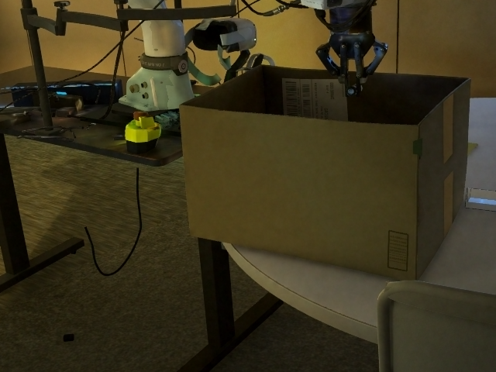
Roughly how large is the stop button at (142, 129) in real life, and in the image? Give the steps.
True span: about 9.7 cm
Edges: (134, 153), (148, 116)
Span in the image = sqrt((148 - 134)^2 + (153 - 116)^2) = 40 px
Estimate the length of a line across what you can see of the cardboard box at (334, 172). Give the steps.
True span: about 54.3 cm
Edges: (183, 163), (465, 180)
Span in the image = sqrt((465 - 183)^2 + (180 - 163)^2) = 283 px
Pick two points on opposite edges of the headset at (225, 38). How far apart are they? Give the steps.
True span: about 16.3 cm
Edges: (196, 24), (246, 49)
Span in the image = sqrt((246 - 196)^2 + (49 - 24)^2) = 56 px
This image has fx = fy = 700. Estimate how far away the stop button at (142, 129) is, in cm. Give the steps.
Depth = focal length * true span / span in the image = 700 * 9.7 / 40 = 169.7 cm
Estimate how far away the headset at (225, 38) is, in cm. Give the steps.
Depth = focal length * true span / span in the image = 700 * 16.3 / 56 = 203.8 cm
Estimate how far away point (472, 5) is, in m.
2.934
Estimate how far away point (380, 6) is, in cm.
317.6
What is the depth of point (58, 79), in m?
2.487
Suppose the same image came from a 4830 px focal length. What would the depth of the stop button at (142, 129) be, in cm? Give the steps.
Depth = focal length * true span / span in the image = 4830 * 9.7 / 40 = 1171.3 cm
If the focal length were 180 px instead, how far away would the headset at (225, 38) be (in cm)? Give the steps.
Depth = focal length * true span / span in the image = 180 * 16.3 / 56 = 52.4 cm
